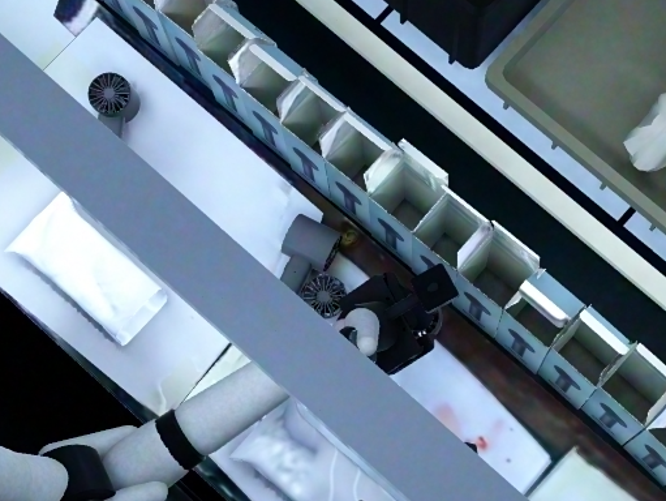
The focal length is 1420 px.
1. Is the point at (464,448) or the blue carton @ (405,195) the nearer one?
the point at (464,448)
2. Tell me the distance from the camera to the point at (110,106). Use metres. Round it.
1.9 m
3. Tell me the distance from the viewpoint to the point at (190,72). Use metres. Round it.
1.9 m
